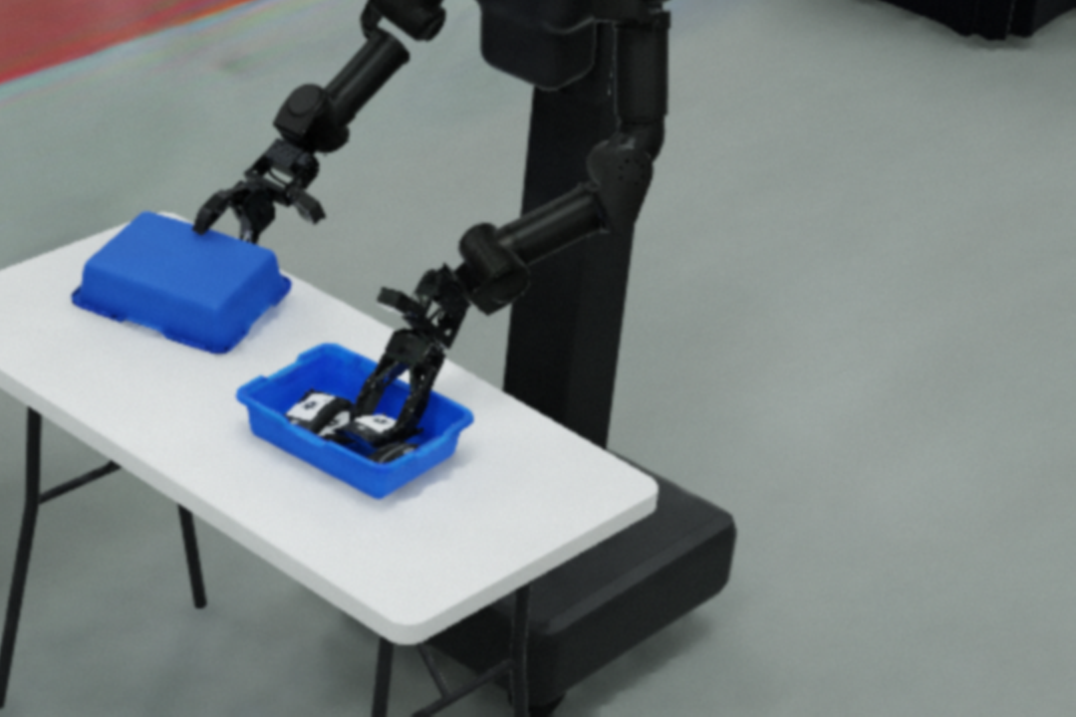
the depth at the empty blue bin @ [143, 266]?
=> 4.45 meters or so.
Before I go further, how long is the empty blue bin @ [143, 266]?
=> I make the empty blue bin @ [143, 266] about 0.31 meters.
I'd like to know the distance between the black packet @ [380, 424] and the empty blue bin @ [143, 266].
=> 0.58 meters or so.
